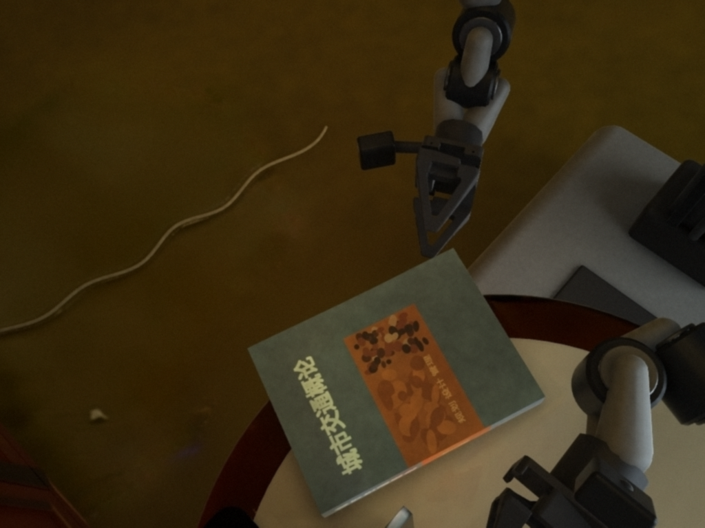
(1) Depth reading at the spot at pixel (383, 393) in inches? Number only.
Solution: 23.8
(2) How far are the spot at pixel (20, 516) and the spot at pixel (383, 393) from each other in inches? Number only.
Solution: 20.2
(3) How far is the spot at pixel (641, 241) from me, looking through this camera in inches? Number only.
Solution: 40.1
